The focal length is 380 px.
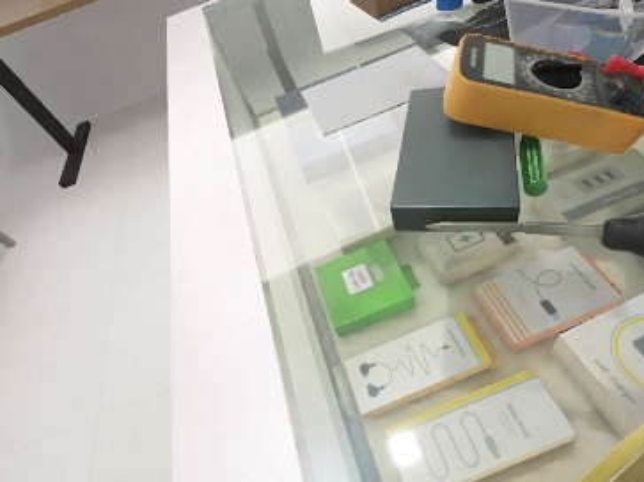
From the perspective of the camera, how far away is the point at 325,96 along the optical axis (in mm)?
433

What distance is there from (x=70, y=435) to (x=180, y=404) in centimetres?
124.0

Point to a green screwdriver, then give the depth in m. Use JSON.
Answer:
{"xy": [527, 155], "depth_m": 0.281}

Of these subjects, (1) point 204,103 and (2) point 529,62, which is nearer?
(2) point 529,62

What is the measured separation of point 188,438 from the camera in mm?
234

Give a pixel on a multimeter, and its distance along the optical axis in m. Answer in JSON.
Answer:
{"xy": [536, 93], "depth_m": 0.256}

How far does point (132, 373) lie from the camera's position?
1.261 m

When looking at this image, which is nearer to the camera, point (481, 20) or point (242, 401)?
point (242, 401)

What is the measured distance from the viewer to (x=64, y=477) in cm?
110.5

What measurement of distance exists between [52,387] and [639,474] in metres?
1.597

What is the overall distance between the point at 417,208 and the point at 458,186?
33mm

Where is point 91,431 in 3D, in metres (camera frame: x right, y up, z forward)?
(-0.682, -0.565, 1.171)

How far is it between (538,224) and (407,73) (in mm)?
257

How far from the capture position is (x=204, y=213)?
36.4cm

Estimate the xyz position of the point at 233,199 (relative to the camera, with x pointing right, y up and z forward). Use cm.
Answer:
(-8.3, 4.0, 36.6)

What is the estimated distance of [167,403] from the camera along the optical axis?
115.9 centimetres

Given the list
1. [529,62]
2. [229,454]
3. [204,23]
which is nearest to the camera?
[229,454]

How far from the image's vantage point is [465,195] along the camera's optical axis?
256 millimetres

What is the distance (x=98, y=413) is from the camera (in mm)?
1202
